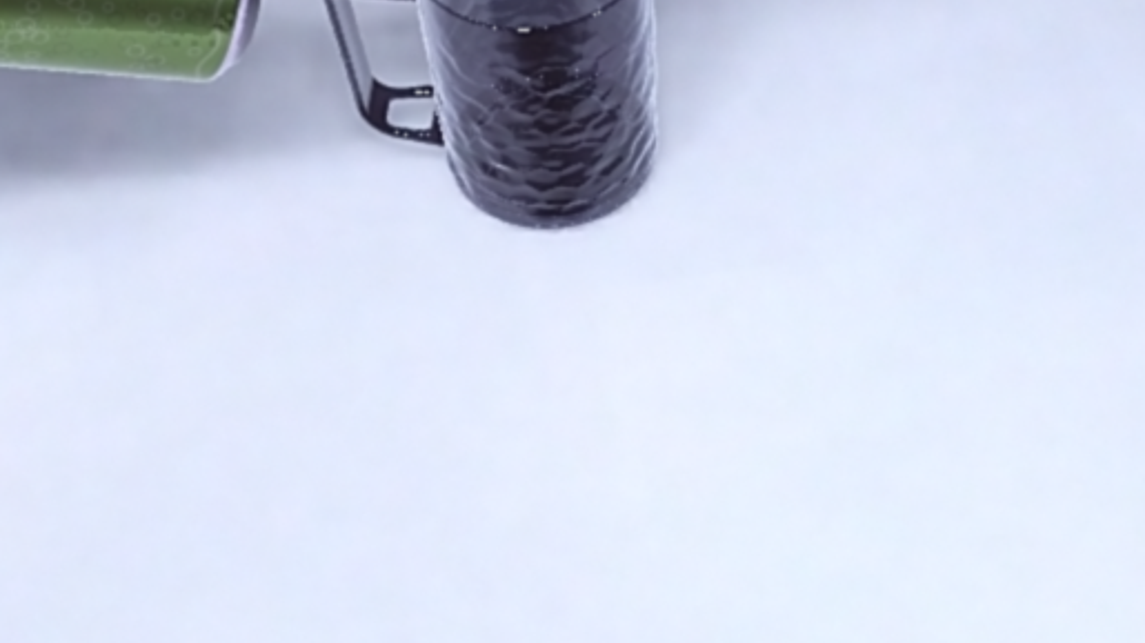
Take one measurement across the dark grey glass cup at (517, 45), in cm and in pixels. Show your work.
Physical size ≈ 10.5 cm
Edges: (340, 53), (655, 40)
Apparent size = √((655 - 340)² + (53 - 40)²) = 315 px
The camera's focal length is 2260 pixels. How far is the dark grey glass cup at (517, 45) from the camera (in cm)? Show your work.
Depth = focal length · physical size / apparent size = 2260 · 10.5 / 315 = 75.3 cm
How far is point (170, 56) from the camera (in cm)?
63.4
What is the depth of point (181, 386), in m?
0.722
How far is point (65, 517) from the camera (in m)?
0.691
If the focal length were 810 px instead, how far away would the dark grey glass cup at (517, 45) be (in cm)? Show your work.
Depth = focal length · physical size / apparent size = 810 · 10.5 / 315 = 27.0 cm
